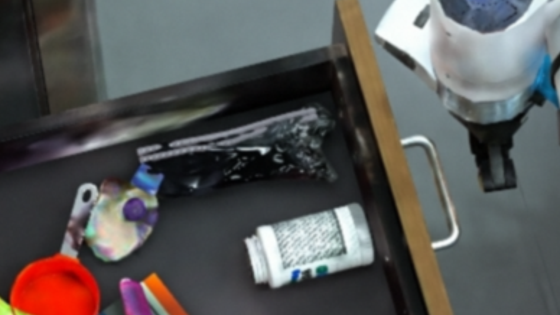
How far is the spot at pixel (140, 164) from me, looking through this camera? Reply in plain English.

Looking through the camera, the spot at pixel (140, 164) is about 313 cm away.

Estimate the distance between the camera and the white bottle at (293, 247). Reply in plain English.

Along the camera's viewing axis, the white bottle at (293, 247) is 307 cm out.

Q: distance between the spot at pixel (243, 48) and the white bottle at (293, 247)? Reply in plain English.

The 3D distance between the spot at pixel (243, 48) and the white bottle at (293, 247) comes to 91 cm.

